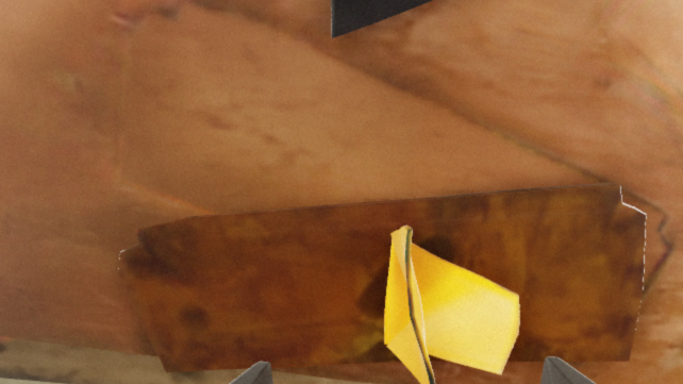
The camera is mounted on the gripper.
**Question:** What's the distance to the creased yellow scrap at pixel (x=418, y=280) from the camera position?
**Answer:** Approximately 13.7 cm.

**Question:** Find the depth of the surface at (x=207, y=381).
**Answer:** Maybe 19.7 cm.

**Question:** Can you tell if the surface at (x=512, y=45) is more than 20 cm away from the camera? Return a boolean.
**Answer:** false

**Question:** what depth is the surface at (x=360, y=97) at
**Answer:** Roughly 12.8 cm.

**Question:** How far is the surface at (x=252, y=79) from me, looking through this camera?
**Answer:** About 13.0 cm.

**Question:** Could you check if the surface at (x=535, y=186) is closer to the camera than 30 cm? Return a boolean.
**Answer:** true

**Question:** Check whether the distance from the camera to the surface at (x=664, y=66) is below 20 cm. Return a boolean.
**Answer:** true

